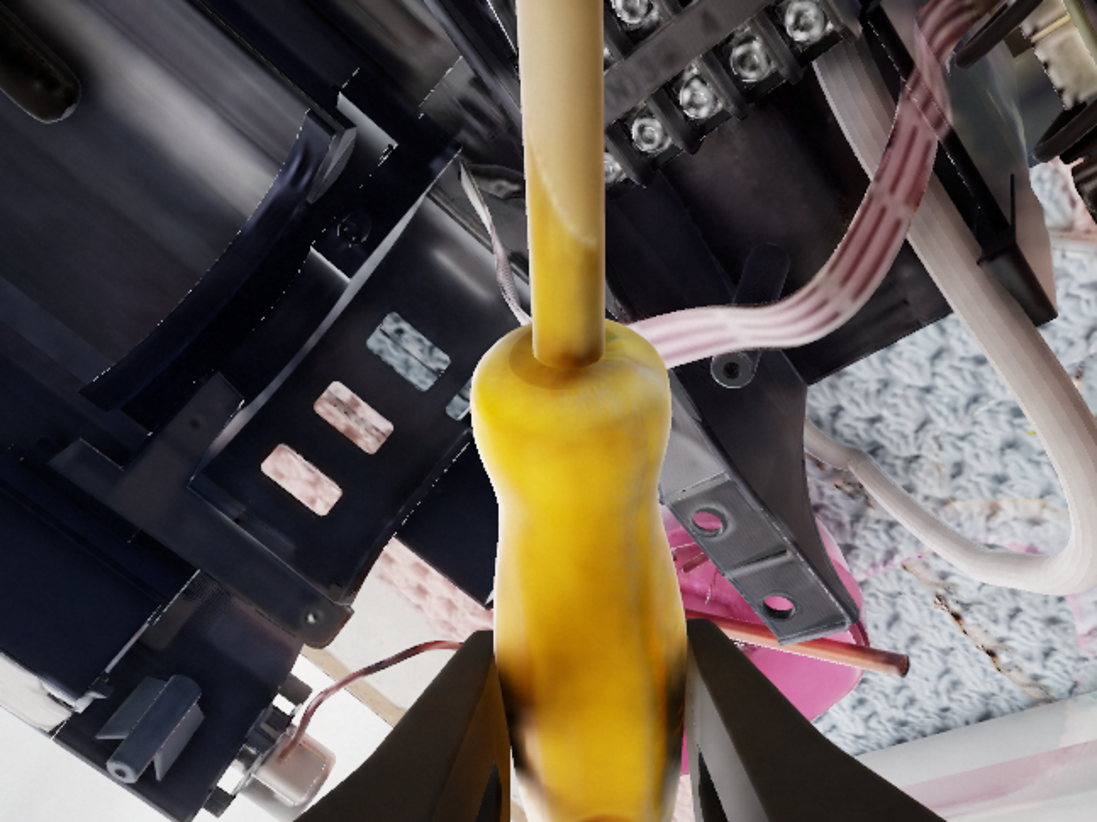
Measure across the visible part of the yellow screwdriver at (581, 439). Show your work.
Physical size ~ 1.5 cm
Edges: (476, 447), (669, 434)
Size in the image = sqrt((669 - 476)**2 + (447 - 434)**2) = 193 px
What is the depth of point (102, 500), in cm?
25.5
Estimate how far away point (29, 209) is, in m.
0.339
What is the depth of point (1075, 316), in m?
0.278
